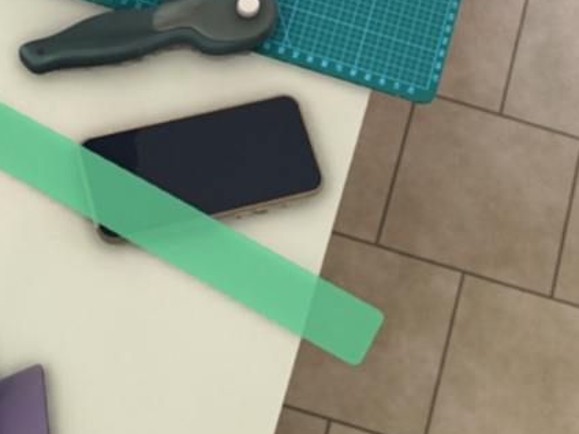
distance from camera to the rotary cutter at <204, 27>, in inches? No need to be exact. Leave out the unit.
29
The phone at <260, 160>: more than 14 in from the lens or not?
Yes.
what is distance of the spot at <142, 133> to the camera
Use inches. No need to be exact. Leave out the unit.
28
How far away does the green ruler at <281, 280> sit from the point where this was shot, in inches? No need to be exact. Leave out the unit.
27
